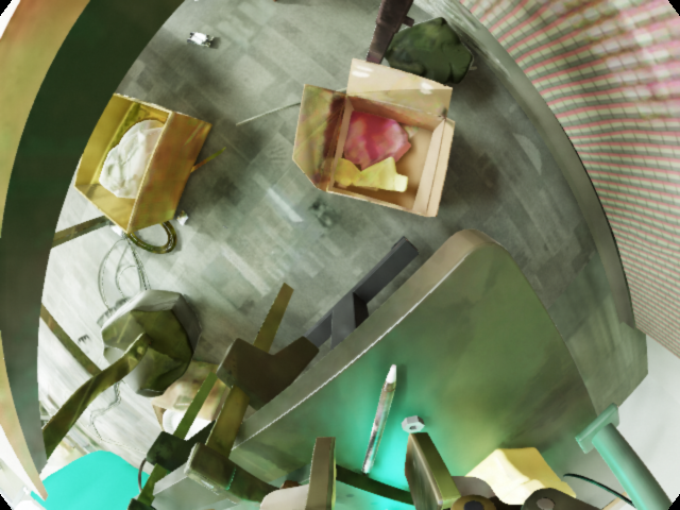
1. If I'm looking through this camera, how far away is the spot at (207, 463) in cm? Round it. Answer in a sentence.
From where the picture was taken, the spot at (207, 463) is about 12 cm away.
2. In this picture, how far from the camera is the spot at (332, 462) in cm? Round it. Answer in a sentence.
The camera is separated from the spot at (332, 462) by 7 cm.
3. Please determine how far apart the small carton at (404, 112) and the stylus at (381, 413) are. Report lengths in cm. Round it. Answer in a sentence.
Taking depth into account, the small carton at (404, 112) and the stylus at (381, 413) are 73 cm apart.
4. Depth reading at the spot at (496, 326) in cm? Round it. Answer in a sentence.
Along the camera's viewing axis, the spot at (496, 326) is 12 cm out.
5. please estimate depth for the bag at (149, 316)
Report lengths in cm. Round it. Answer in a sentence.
The bag at (149, 316) lies at roughly 73 cm from the camera.
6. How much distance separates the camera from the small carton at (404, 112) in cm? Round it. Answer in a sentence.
In camera coordinates, the small carton at (404, 112) has a depth of 68 cm.
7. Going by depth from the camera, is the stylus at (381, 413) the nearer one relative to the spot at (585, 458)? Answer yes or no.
Yes.
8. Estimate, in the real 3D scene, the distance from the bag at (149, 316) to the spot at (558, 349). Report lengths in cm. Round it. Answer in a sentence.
The real-world distance between the bag at (149, 316) and the spot at (558, 349) is approximately 94 cm.
